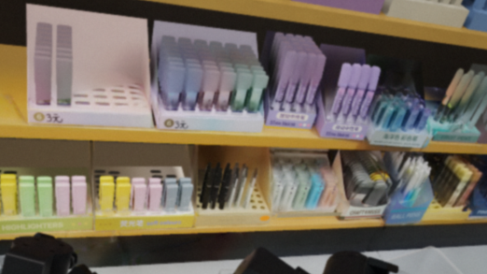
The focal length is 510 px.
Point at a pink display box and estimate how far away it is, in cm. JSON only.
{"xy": [87, 76], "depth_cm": 84.2}
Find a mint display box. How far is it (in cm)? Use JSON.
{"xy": [447, 127], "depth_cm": 104.6}
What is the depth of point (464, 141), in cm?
106.8
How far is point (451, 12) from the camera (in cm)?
89.0
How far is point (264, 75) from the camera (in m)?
0.839
